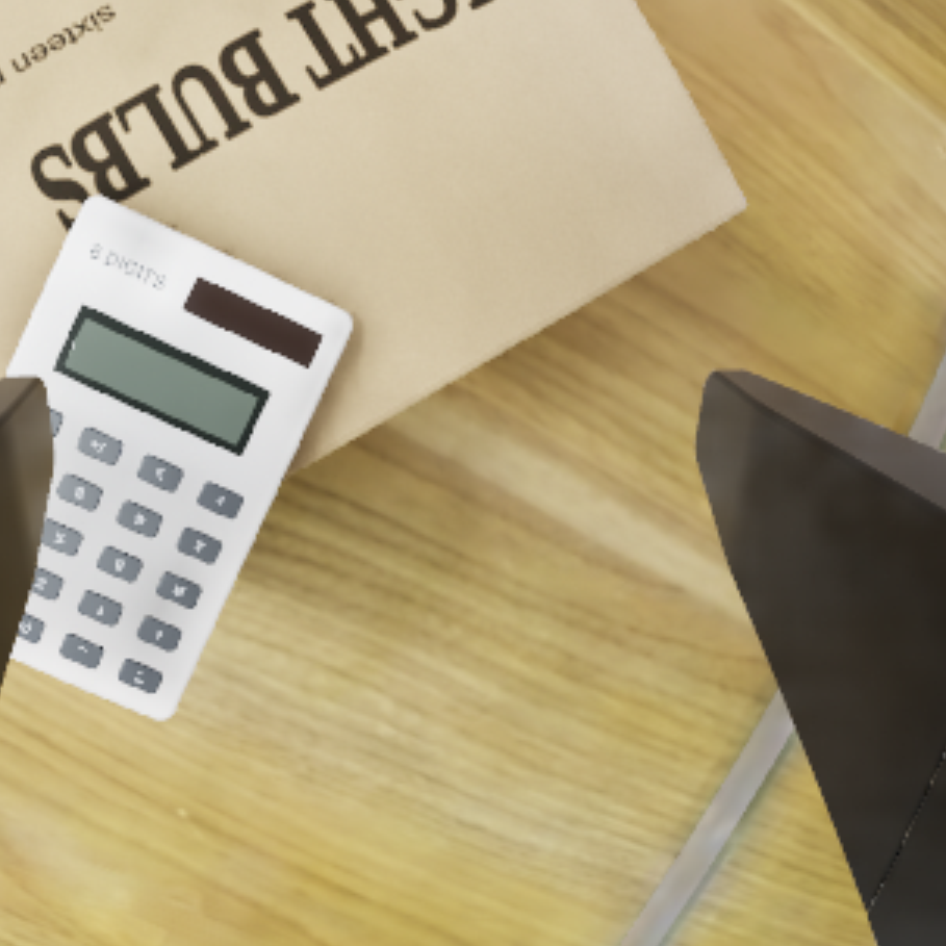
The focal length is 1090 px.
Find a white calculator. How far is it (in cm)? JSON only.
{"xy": [185, 451], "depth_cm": 19.7}
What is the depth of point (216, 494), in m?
0.20
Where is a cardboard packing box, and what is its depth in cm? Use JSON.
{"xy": [444, 88], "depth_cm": 20.5}
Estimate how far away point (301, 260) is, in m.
0.20
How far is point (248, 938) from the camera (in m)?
0.30
